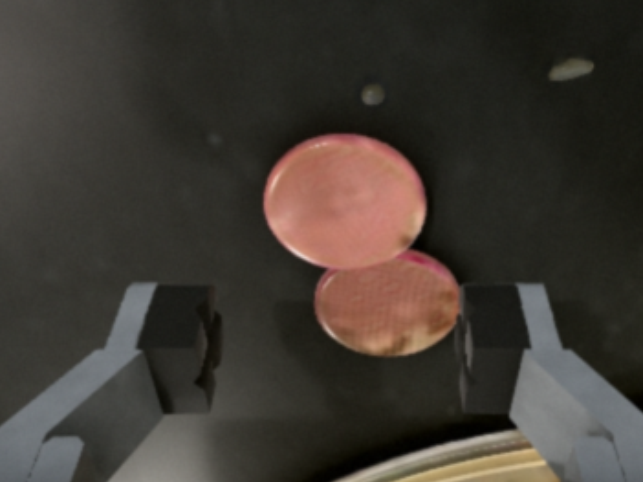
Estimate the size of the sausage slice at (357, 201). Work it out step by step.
Physical size ~ 3.3 cm
Endpoints: (263, 201), (424, 201)
Apparent size = 424 - 263 = 161 px
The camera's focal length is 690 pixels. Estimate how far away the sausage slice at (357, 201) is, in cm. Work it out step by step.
Depth = focal length * physical size / apparent size = 690 * 3.3 / 161 = 14.1 cm
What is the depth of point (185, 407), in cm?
12.2
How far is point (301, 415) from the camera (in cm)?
19.8
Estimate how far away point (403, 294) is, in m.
0.161
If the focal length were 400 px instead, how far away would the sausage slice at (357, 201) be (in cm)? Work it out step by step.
Depth = focal length * physical size / apparent size = 400 * 3.3 / 161 = 8.2 cm
